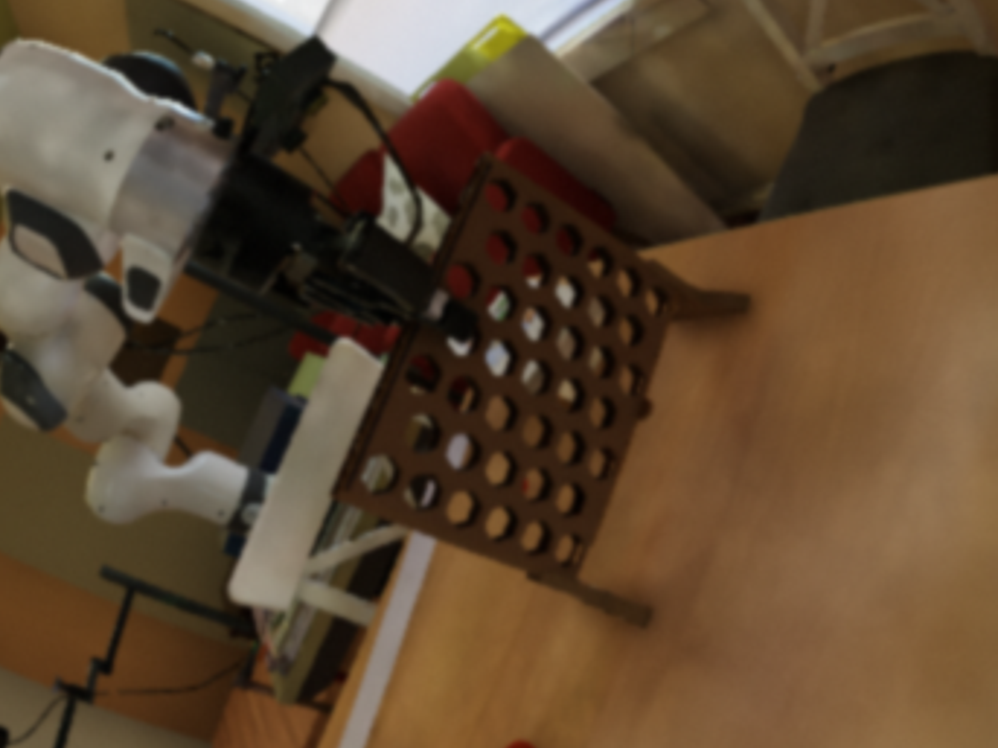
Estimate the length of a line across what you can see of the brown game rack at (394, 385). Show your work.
True span ≈ 25.8 cm
Opposite edges: (489, 558), (622, 241)
Span in the image = √((622 - 489)² + (558 - 241)²) = 344 px
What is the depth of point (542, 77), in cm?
143.2
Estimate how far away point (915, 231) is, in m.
0.374
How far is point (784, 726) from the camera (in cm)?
30.9
